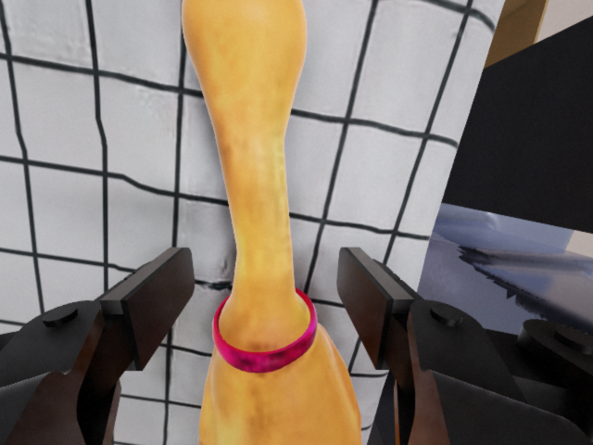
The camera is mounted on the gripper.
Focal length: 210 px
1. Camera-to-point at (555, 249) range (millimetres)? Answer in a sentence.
It's roughly 354 mm from the lens.
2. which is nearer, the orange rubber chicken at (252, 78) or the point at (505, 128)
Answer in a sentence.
The orange rubber chicken at (252, 78) is in front.
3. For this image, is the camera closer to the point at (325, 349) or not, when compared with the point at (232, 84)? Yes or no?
no
